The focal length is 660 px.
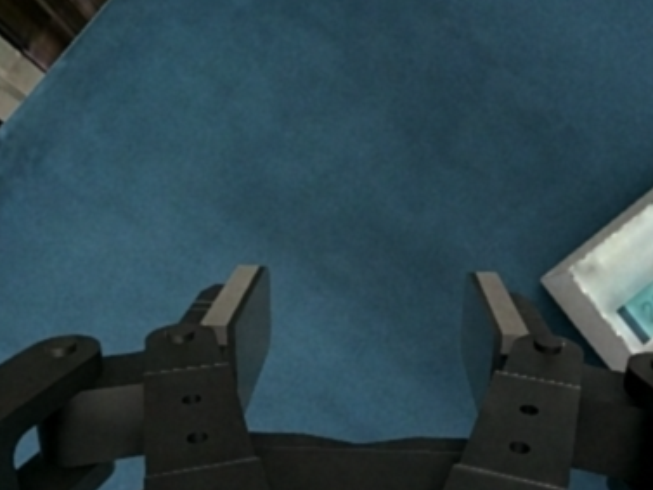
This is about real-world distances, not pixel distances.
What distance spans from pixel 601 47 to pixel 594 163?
51 millimetres

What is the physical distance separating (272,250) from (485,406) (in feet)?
0.643

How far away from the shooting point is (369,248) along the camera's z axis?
27.4cm

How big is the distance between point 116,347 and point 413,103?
0.159 m

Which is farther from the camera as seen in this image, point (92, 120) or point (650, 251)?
point (92, 120)

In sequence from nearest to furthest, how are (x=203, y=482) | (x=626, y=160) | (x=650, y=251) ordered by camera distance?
(x=203, y=482)
(x=650, y=251)
(x=626, y=160)

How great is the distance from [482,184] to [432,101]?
0.041 meters

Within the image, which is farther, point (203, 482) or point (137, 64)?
point (137, 64)

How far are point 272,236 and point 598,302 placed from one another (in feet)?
0.426

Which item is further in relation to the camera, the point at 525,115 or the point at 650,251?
the point at 525,115

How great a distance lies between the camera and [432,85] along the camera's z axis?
11.09 inches

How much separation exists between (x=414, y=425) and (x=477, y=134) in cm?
12.4

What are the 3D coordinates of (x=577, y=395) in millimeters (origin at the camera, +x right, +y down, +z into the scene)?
(34, 20, 87)

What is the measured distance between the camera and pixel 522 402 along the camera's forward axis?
8.6 cm

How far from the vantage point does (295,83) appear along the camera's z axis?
28.4 centimetres

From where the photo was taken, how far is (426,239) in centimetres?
27.4

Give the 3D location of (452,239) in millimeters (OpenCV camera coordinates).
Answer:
(53, -2, 273)

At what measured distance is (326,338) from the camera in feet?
0.885

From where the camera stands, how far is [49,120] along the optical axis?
28.5cm

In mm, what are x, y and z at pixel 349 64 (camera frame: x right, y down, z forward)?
(10, -76, 284)

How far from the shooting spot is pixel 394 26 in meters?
0.286

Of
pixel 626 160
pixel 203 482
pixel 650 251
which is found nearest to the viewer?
pixel 203 482

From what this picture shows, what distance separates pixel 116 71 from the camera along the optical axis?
0.287 meters
